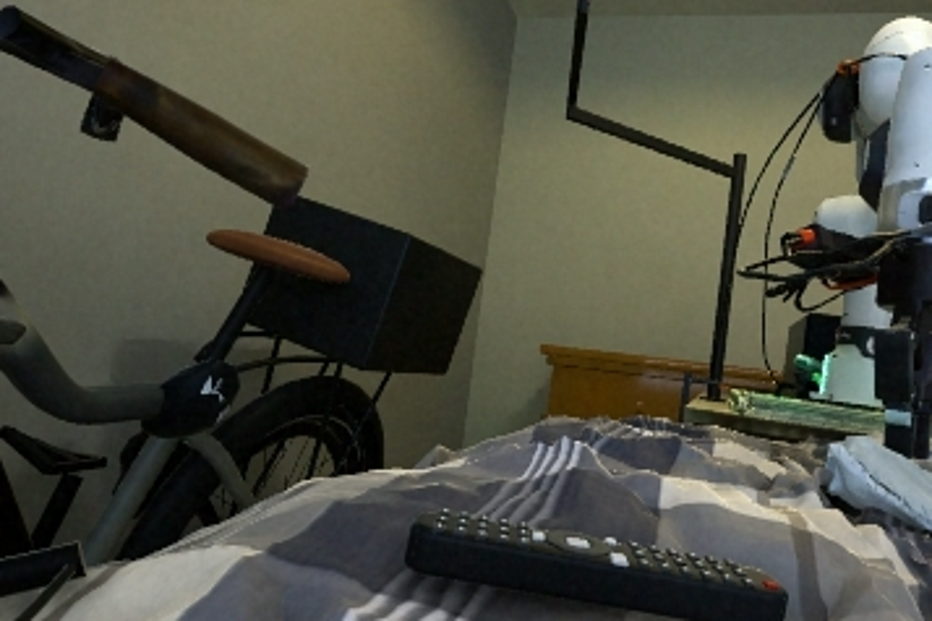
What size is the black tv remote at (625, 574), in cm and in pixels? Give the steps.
True span ≈ 16.6 cm
Opposite edges: (407, 537), (788, 603)
Apparent span = √((788 - 407)² + (603 - 537)²) = 387 px
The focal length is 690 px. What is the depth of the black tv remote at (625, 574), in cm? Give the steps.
Distance from the camera = focal length × true span / apparent span = 690 × 16.6 / 387 = 29.6 cm
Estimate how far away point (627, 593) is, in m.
0.29
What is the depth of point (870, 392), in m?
1.21
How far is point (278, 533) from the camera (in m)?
0.33
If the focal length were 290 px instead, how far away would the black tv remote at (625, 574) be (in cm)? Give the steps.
Distance from the camera = focal length × true span / apparent span = 290 × 16.6 / 387 = 12.4 cm
